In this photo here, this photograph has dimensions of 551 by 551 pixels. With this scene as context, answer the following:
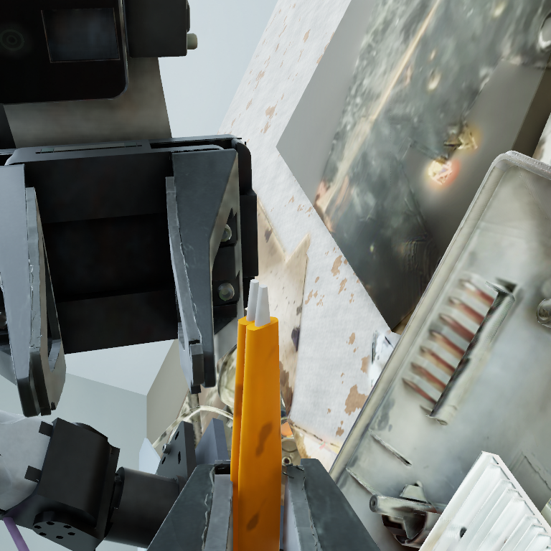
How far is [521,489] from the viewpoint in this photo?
0.849ft

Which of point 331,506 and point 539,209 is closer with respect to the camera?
point 331,506

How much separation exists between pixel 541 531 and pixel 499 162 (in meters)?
0.160

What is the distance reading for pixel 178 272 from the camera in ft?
0.535

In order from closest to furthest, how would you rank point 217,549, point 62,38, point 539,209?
1. point 217,549
2. point 62,38
3. point 539,209

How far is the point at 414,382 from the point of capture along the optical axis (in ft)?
1.084

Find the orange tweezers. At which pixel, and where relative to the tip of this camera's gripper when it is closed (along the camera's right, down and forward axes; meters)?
(262, 449), offset (0.001, -0.010, -0.011)

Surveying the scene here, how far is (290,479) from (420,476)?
0.883 feet

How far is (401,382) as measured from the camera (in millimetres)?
334

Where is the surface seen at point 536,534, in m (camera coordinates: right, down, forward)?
(0.096, 0.096, 0.236)

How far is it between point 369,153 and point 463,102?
4.38 inches

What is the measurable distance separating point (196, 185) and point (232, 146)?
0.141ft

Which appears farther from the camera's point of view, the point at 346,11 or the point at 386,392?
the point at 346,11

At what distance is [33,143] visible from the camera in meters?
0.215

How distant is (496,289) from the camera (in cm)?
30.1

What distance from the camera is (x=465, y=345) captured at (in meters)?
0.315

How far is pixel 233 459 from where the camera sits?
0.277 ft

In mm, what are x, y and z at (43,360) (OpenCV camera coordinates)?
(-53, 19, 145)
